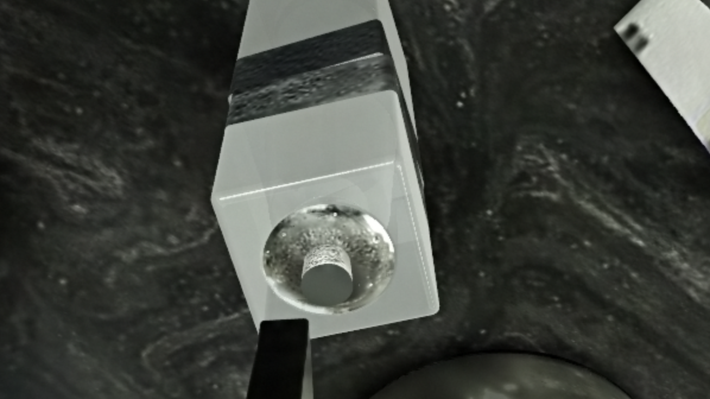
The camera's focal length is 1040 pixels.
TCP line-up move for the gray rectangular container - 1.7 inches left and 0.6 inches up
the point at [525, 396] depth along approach from the gripper tips - 8.7 inches
forward reach from fingertips to the gray rectangular container - 4.0 inches
the point at [424, 150] offset from the fingertips along pointing direction - 9.2 inches
gripper line to the point at [525, 396], vertical (wrist cam) - 5.1 inches down
